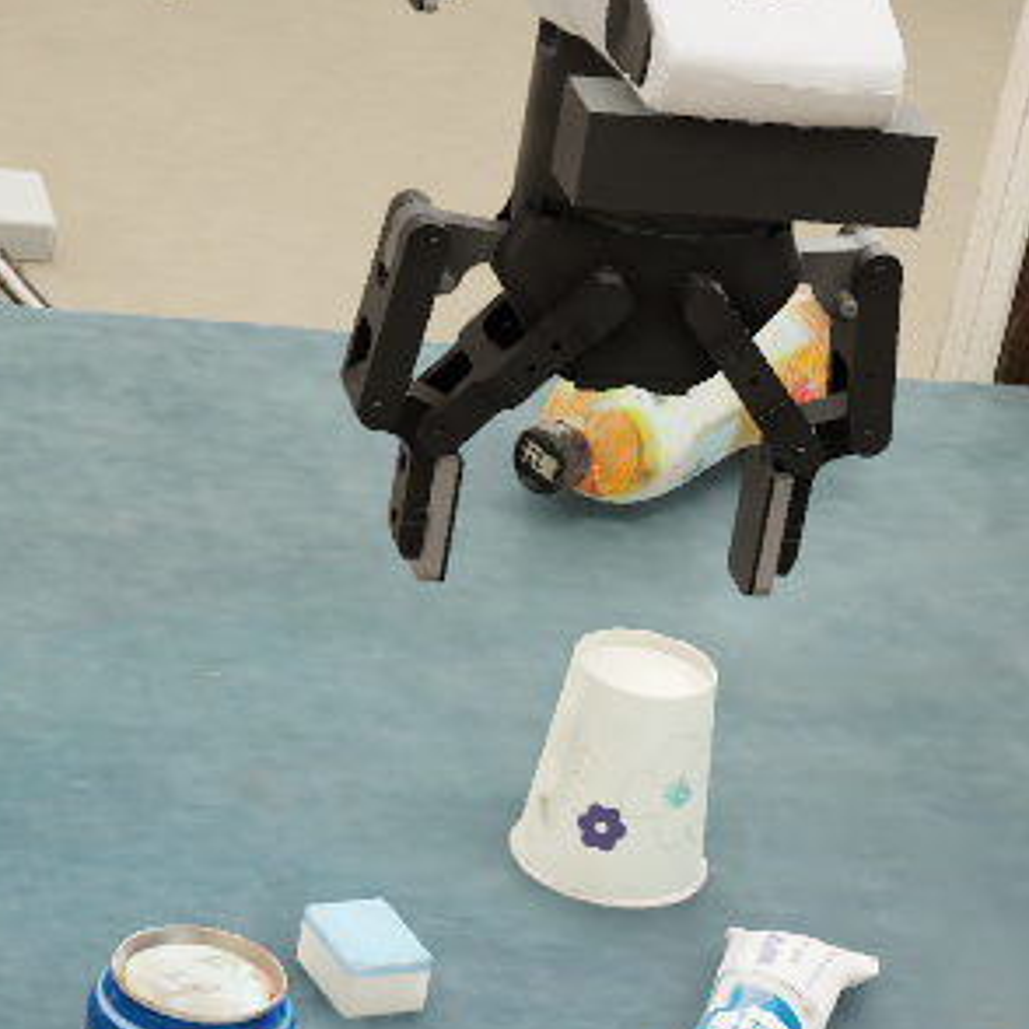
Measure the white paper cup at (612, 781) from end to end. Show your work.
Actual size ≈ 10.3 cm
Opposite edges: (606, 905), (621, 630)
Apparent size = sqrt((621 - 606)^2 + (905 - 630)^2) = 275 px
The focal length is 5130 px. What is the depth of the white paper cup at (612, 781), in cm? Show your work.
Depth = focal length * actual size / apparent size = 5130 * 10.3 / 275 = 192.1 cm
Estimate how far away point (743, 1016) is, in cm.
175.9
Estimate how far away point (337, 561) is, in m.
2.108
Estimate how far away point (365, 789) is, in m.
1.936
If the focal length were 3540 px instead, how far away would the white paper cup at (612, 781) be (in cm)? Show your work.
Depth = focal length * actual size / apparent size = 3540 * 10.3 / 275 = 132.6 cm
